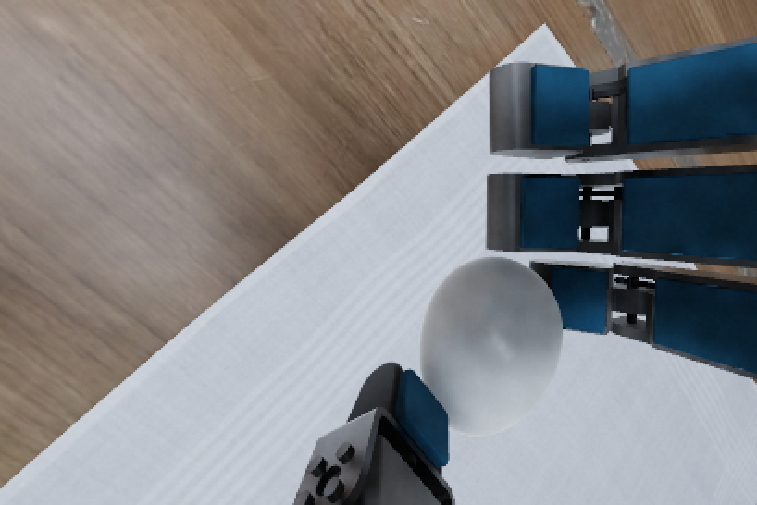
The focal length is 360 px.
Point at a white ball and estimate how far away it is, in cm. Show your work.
Position in the image: (471, 346)
Endpoints: (490, 257), (490, 434)
Size in the image = 434 - 257 = 177 px
Physical size ≈ 5.4 cm
Depth = focal length · physical size / size in the image = 360 · 5.4 / 177 = 11.0 cm
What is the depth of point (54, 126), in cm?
12.0
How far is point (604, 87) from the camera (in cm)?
11.4
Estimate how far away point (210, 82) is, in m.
0.138
